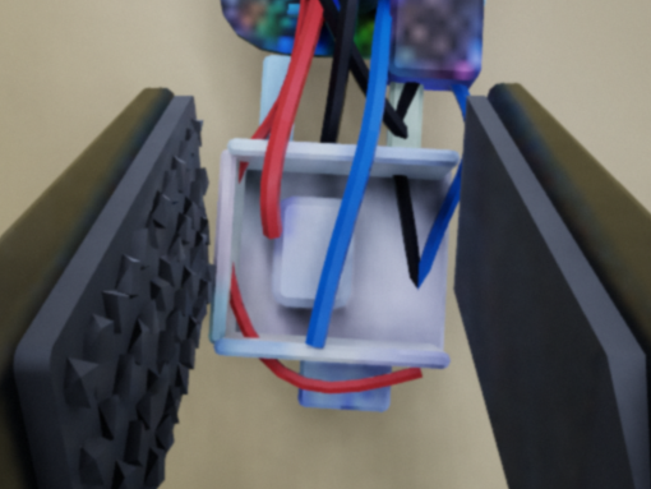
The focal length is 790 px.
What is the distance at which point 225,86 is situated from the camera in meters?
0.151

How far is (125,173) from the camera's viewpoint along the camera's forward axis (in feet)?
0.215

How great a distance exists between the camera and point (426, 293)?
106mm

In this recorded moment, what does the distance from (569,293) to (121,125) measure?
44 mm

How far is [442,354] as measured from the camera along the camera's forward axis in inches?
3.67

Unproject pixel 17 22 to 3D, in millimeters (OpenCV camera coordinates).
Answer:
(-60, -43, 151)

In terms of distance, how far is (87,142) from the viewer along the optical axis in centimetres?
15.0

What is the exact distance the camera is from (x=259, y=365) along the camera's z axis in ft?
0.488

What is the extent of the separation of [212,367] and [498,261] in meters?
0.090

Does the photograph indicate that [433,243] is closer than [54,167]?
Yes

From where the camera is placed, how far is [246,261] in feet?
0.350

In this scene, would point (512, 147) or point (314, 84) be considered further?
point (314, 84)

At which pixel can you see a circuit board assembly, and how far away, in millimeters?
(310, 262), 99 millimeters

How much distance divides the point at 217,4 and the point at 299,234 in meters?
0.072

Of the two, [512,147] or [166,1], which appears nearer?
[512,147]

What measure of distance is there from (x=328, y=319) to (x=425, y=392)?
0.063 meters

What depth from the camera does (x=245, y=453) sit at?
148 millimetres

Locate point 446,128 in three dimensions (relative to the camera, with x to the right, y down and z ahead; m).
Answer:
(0.023, -0.022, 0.151)
